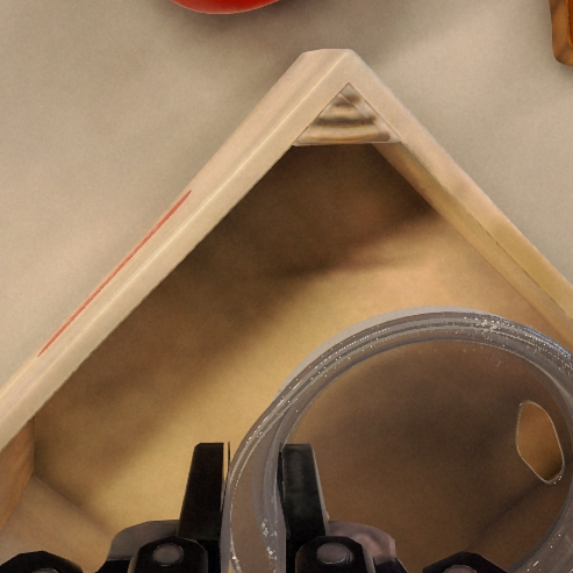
- Is the surface at (242,322) located more distant from the camera compared to the surface at (253,164)? Return a boolean.
- True
- Is the surface at (137,284) located more distant from the camera compared to the surface at (381,174)? Return a boolean.
- False
- Is the gap between the camera and the surface at (484,38) smaller than 30 centimetres? Return a boolean.
- True
- What's the spatial distance between the surface at (106,536) and the surface at (137,284)?
- 10.3 centimetres
- Estimate the camera's range to the surface at (174,93).
- 19.8 centimetres
